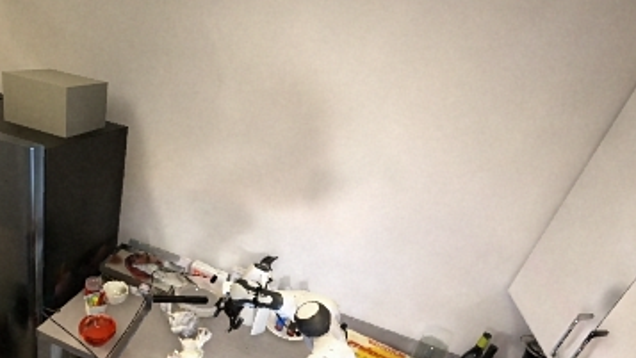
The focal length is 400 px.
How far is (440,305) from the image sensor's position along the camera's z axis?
207.5 centimetres

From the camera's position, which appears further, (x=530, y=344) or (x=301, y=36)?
(x=530, y=344)

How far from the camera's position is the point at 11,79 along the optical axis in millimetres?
1413

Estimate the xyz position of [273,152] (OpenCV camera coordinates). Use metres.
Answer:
(-0.256, -0.120, 1.930)

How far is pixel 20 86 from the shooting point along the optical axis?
141.9 centimetres

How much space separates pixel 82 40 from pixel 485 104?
5.916 ft

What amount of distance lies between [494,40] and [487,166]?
1.515 ft

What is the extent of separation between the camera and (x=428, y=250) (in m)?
2.01

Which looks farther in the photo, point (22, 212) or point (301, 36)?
point (301, 36)

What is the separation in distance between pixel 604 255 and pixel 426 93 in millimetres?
770

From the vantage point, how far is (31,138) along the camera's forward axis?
4.525 ft

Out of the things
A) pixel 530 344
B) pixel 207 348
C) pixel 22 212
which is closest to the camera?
pixel 22 212

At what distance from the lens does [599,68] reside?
1793 mm

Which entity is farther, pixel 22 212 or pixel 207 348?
pixel 207 348

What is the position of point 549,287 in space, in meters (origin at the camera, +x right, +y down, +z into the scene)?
(0.736, 0.406, 1.747)

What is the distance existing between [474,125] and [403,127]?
0.24 metres

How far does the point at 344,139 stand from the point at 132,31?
1116mm

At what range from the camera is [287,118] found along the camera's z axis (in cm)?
188.5

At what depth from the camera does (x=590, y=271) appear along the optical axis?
5.202 ft

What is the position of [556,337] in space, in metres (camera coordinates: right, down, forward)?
(0.700, 0.534, 1.593)

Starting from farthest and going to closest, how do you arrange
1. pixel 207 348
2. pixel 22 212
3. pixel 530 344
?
pixel 530 344 > pixel 207 348 > pixel 22 212

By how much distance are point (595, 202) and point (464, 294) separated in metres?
0.61

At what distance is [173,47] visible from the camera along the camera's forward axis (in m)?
1.82
